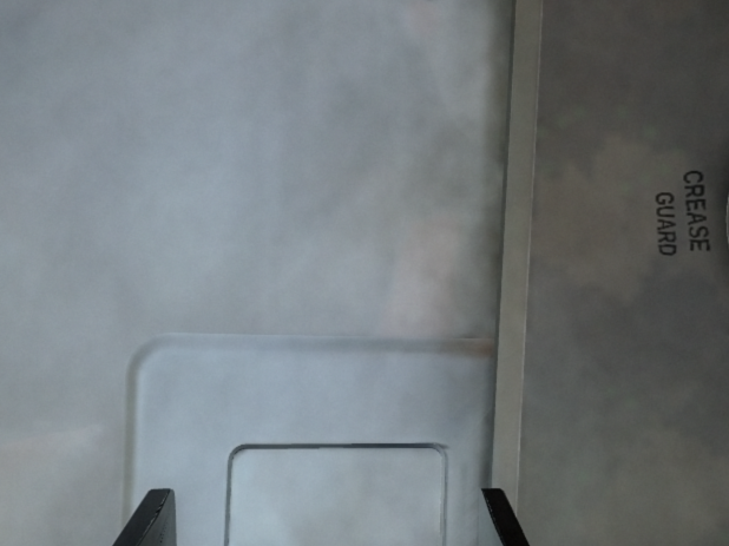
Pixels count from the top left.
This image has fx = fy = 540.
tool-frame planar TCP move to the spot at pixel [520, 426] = right by 2.7 inches / up by 0.3 inches
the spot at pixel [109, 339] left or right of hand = left
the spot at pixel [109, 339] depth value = 8.1 inches
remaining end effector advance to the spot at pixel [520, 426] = 1.2 inches
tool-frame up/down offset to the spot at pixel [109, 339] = up by 1.4 inches
